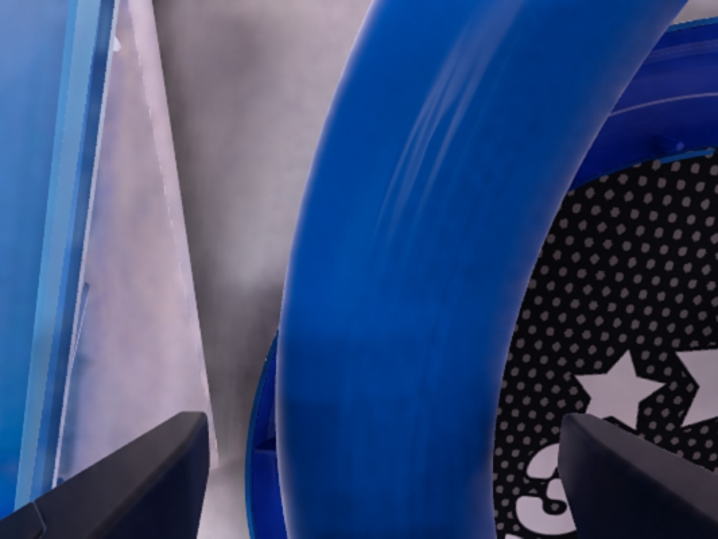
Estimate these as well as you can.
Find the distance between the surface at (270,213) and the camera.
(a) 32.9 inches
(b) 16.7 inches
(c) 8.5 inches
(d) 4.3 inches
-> (c)
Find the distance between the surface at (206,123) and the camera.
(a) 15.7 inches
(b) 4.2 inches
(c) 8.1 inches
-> (c)
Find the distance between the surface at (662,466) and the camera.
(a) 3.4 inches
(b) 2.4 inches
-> (a)
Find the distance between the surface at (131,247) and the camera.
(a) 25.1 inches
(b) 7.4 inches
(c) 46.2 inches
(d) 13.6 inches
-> (b)
